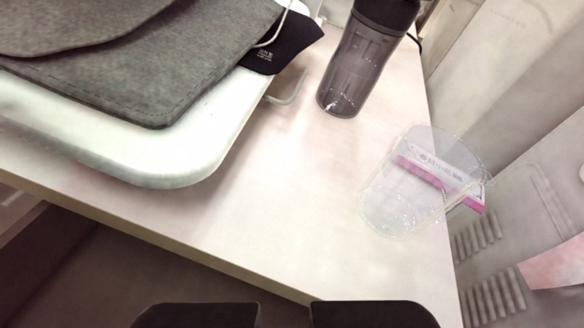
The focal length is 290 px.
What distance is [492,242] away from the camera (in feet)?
1.27

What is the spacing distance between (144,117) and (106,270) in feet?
0.79

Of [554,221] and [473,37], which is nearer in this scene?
[554,221]

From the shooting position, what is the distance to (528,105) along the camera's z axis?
0.39m

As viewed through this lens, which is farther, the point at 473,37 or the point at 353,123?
the point at 473,37

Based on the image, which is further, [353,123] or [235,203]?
[353,123]

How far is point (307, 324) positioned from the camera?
375 mm

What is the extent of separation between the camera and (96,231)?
1.226ft

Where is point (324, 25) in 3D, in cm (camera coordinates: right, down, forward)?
(7.0, -30.2, 63.5)

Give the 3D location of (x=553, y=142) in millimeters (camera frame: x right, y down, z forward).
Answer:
(322, -26, 359)

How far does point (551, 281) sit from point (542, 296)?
34 mm

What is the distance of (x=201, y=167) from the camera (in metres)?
0.21

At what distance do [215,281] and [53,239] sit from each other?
0.599ft

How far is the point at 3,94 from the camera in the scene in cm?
19.8

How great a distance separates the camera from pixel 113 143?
19.9 cm

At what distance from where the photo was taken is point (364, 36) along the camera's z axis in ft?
1.07

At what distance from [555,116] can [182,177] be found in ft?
1.54
